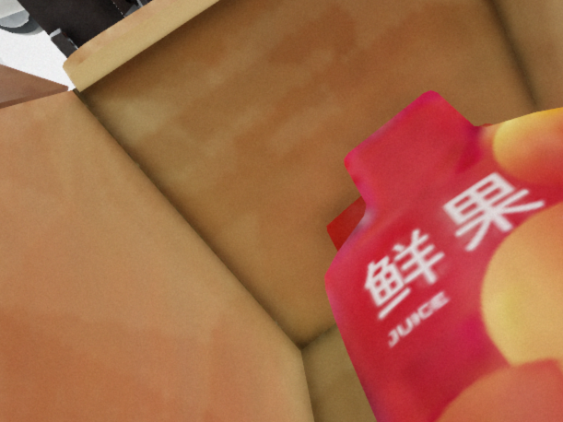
[request] When you look at this photo, can you tell me which of the two, the point at (125, 226) or the point at (337, 105), is positioned farther away from the camera that took it?
[reply] the point at (337, 105)
[request] distance camera the point at (21, 345)
[reply] roughly 0.080 metres
[request] What's the distance to the point at (207, 49) from the camera position?
[reply] roughly 0.169 metres
[request] I'd like the distance from the camera to the point at (404, 198).
[reply] roughly 0.107 metres
[request] Estimate the real-world distance between the point at (454, 162) and the point at (125, 226).
[reply] roughly 0.087 metres
[request] Work out whether the point at (83, 3) or the point at (454, 162) is the more distant one.
[reply] the point at (83, 3)
[request] Please determine how far apart the point at (83, 3) and the point at (337, 105) are.
[reply] roughly 0.114 metres
